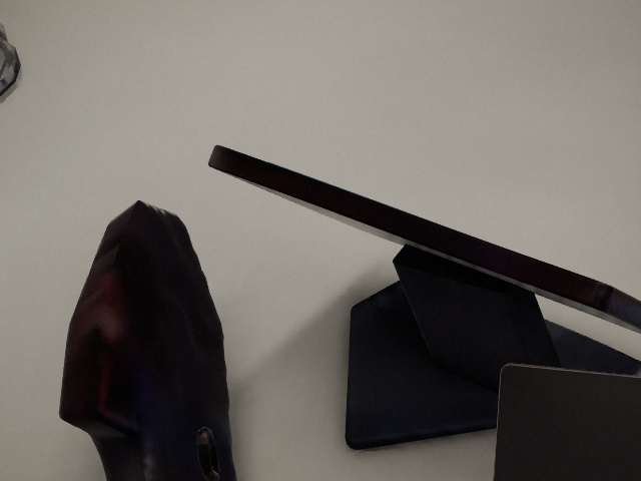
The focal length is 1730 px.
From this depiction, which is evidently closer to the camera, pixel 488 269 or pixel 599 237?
pixel 488 269

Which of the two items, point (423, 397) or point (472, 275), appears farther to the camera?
point (423, 397)

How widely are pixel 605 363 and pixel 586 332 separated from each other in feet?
0.11

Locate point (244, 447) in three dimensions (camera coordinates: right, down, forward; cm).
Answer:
(-4.7, 13.0, 108.6)

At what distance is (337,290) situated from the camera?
1.18 meters

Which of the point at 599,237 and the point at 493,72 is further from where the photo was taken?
the point at 493,72

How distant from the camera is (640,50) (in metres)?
1.34

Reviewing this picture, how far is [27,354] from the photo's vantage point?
1.18 meters

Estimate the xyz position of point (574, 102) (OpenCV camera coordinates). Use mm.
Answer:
(191, -103, 1302)

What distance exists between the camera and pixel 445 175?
1.26m

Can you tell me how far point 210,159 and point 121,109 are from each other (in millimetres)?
363

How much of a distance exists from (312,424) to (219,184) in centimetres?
25.7

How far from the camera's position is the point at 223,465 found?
1.03 meters

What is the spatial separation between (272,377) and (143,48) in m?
0.41

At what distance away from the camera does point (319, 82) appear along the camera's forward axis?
1.36m

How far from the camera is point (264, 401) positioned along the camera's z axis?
111.3 centimetres

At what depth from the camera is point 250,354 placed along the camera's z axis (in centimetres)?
114.7

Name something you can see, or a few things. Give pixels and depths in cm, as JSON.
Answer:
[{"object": "tablet", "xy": [454, 332], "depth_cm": 105.6}]
